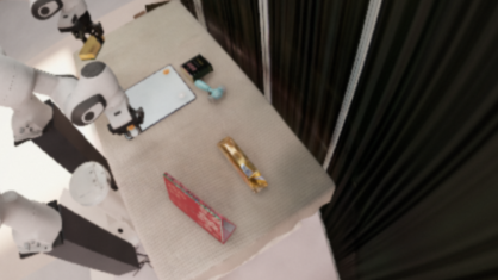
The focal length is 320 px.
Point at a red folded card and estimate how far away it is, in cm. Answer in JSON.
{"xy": [209, 216], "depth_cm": 80.8}
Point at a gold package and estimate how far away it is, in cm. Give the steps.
Position in the image: (259, 181)
Edges: (223, 139), (261, 189)
Apparent size = √((261 - 223)² + (189 - 139)²) = 63 px
True size ≈ 20.6 cm
Depth = focal length · true size / apparent size = 320 · 20.6 / 63 = 104.6 cm
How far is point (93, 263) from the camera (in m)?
1.247
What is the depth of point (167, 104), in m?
1.166
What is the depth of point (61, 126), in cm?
125.7
